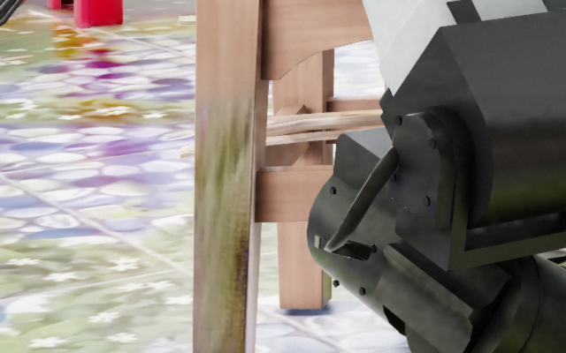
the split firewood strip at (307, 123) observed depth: 122.2 cm
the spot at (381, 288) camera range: 82.5 cm
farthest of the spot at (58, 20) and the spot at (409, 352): the spot at (58, 20)
